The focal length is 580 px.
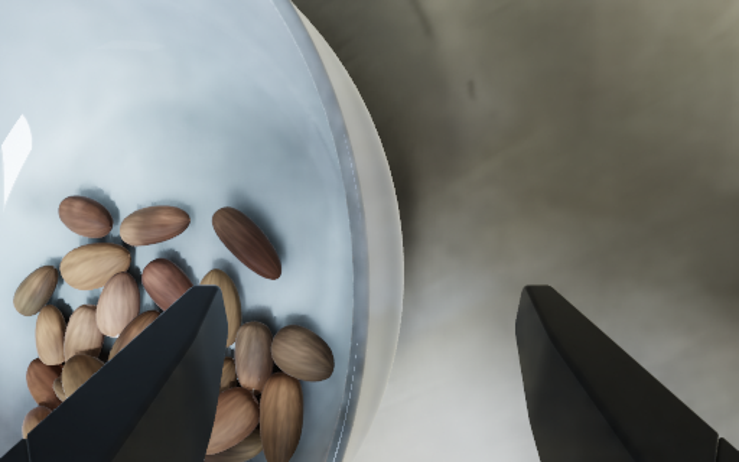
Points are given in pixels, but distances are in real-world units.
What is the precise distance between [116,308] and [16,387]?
5.0 centimetres

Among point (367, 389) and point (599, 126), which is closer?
point (367, 389)

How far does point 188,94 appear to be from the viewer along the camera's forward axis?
0.178 metres

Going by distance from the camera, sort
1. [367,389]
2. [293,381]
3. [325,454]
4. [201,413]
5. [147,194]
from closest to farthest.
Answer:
[201,413] < [367,389] < [325,454] < [293,381] < [147,194]

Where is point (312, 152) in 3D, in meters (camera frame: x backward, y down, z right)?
(-0.162, -0.022, -0.016)

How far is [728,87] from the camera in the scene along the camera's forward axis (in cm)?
13.7

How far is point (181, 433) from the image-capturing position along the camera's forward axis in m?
0.076

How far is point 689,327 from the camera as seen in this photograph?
5.52 inches

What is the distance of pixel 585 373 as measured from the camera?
0.233 feet

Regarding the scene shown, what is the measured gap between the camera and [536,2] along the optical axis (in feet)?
0.496

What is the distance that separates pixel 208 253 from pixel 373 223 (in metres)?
0.088

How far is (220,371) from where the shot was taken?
9.1 centimetres

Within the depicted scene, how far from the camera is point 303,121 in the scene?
6.33 inches

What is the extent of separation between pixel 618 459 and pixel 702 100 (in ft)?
0.355

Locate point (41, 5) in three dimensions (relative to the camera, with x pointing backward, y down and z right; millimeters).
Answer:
(-168, -65, -95)

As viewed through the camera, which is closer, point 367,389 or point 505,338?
point 367,389

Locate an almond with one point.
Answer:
(31, 292)

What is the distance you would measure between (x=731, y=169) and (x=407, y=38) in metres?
0.088
